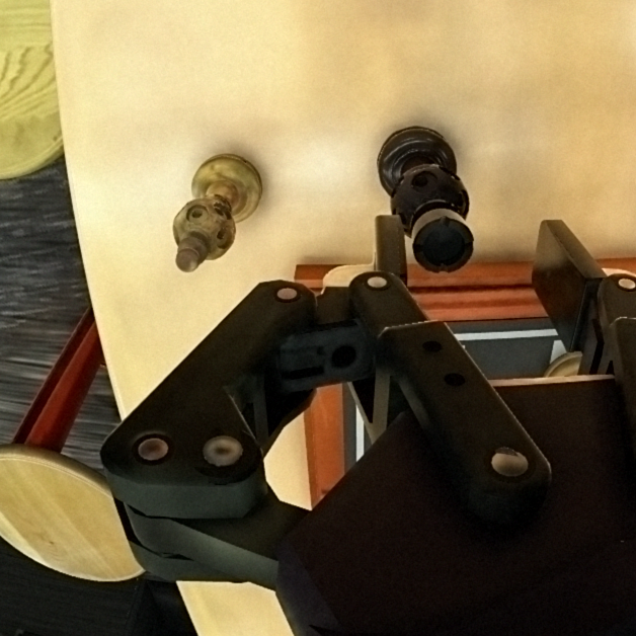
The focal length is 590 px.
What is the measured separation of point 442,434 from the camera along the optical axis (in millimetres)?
80

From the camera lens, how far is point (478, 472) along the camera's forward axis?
72 millimetres

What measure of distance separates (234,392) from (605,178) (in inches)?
7.69

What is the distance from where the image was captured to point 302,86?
209 mm

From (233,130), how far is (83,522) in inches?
33.35

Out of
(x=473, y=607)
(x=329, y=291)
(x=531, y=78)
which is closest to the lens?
(x=473, y=607)

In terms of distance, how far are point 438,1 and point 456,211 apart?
0.086 metres

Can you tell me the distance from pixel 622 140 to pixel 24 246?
1467 millimetres

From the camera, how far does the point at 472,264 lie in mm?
243

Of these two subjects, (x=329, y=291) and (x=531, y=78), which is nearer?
(x=329, y=291)

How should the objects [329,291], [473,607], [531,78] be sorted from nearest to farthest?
[473,607] → [329,291] → [531,78]

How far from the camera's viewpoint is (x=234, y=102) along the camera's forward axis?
21.3 centimetres

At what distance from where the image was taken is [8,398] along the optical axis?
168.1 cm

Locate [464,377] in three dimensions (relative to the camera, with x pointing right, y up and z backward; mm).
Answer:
(22, -9, -88)

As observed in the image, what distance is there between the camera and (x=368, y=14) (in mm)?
193

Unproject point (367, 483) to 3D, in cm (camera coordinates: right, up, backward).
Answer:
(0.7, -2.3, -8.1)

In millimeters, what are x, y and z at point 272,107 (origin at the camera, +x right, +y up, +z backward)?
(-18, 79, -214)

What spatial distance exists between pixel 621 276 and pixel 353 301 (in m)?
0.061

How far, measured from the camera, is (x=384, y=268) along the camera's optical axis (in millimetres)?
132

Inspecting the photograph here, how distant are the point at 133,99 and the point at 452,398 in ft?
0.611

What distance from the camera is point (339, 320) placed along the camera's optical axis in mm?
120
